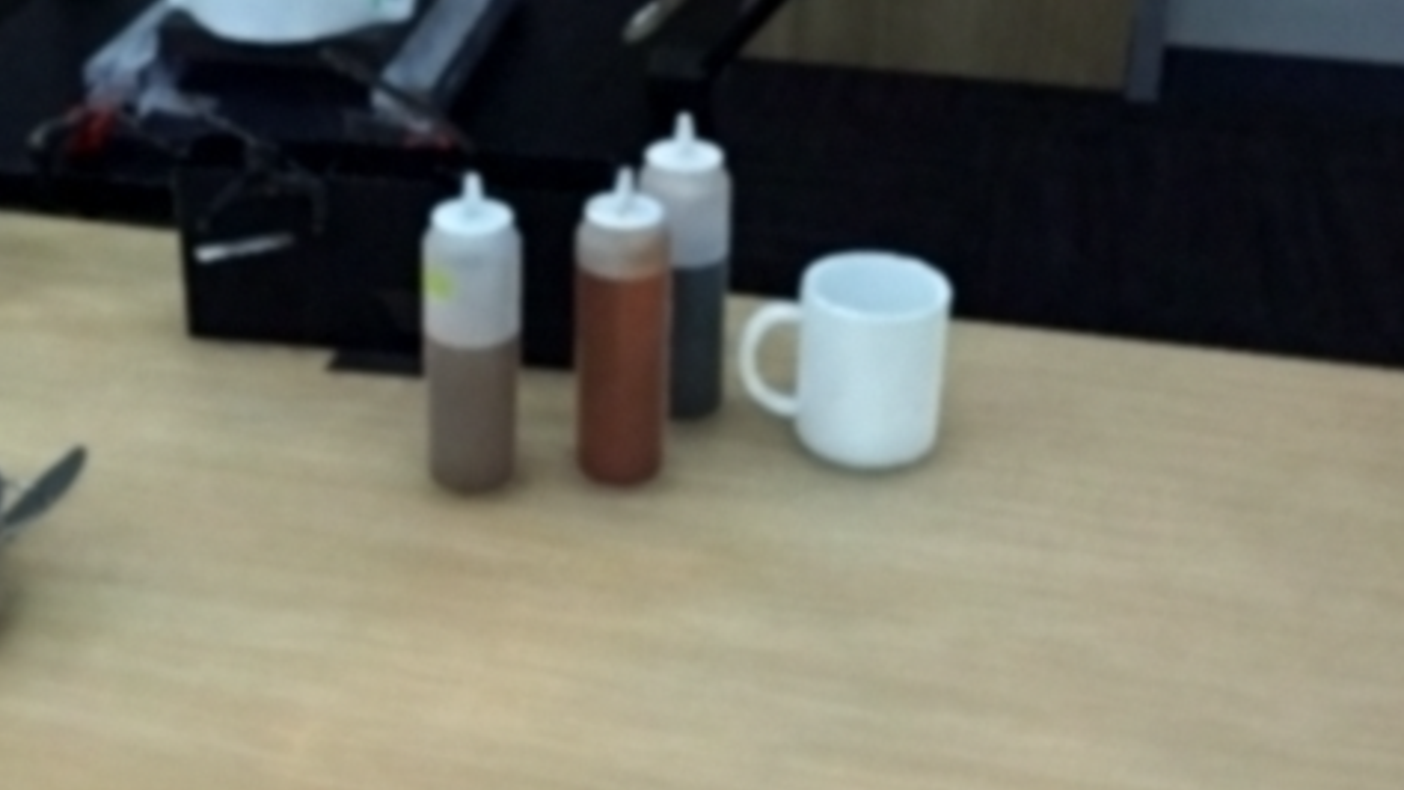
gripper aperture needed for the white cup located at (891, 348)? Use mm. Just the number.
Answer: 106
Let's figure out how wide the squeeze bottle located at (627, 372) is. Use mm. Just the number.
Answer: 47
